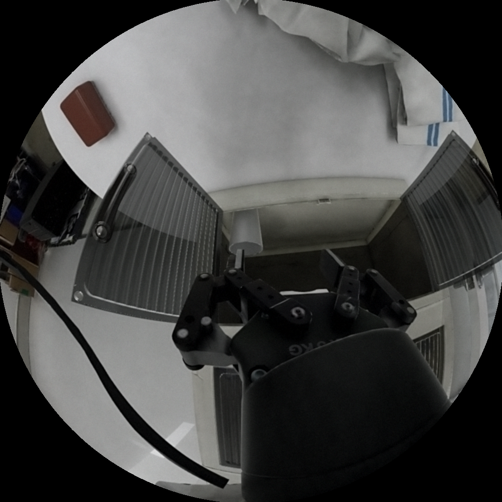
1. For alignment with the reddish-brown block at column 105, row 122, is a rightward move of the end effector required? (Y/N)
N
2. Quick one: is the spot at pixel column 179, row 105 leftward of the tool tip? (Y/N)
Y
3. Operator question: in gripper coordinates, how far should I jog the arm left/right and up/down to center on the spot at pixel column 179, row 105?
left: 12.4 centimetres / up: 18.7 centimetres
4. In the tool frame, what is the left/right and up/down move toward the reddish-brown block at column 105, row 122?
left: 23.4 centimetres / up: 18.4 centimetres
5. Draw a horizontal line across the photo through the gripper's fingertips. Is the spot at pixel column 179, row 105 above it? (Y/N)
Y
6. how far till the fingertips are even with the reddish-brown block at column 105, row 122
5.1 centimetres
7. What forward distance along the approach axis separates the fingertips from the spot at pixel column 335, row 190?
14.2 centimetres
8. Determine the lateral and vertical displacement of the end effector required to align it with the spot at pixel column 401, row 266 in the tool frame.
right: 35.1 centimetres / down: 9.3 centimetres
